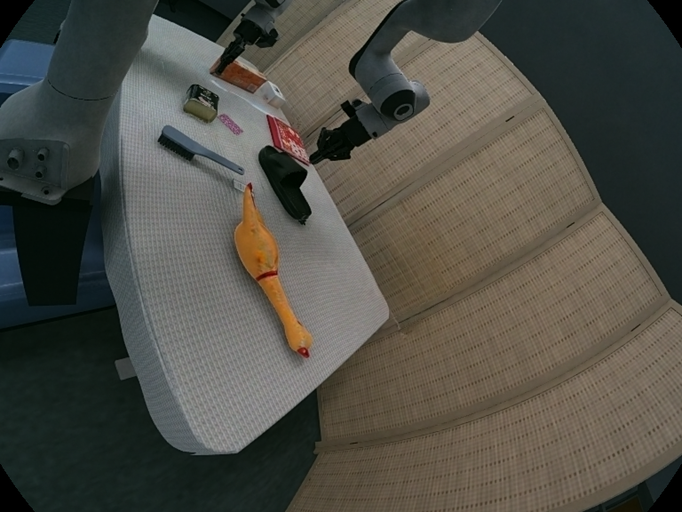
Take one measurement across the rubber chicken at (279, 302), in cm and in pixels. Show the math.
Physical span ≈ 27.5 cm
Edges: (242, 212), (302, 355)
Apparent span = √((302 − 242)² + (355 − 212)²) = 155 px
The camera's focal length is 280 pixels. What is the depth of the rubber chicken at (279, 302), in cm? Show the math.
Depth = focal length × physical span ÷ apparent span = 280 × 27.5 ÷ 155 = 49.7 cm
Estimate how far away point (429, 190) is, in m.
1.061
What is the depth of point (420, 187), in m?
1.068
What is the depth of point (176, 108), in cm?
54.0
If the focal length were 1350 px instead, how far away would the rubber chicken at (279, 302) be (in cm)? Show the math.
Depth = focal length × physical span ÷ apparent span = 1350 × 27.5 ÷ 155 = 239.5 cm
